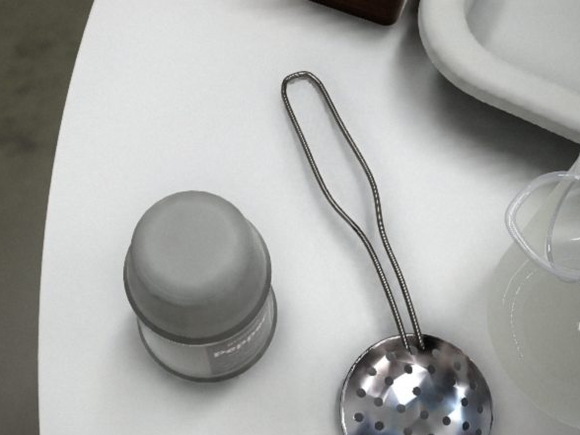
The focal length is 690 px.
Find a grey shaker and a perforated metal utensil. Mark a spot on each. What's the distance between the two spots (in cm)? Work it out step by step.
Grey shaker: at (200, 315), depth ≈ 16.0 cm
Perforated metal utensil: at (402, 388), depth ≈ 20.4 cm
Difference across the image ≈ 6.4 cm
Depth difference = 20.4 − 16.0 = 4.4 cm
Total distance = √(difference across the image² + depth difference²) = √(6.4² + 4.4²) = 7.8 cm
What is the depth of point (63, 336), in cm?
22.5
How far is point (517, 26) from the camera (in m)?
0.253
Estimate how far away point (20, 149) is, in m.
1.070
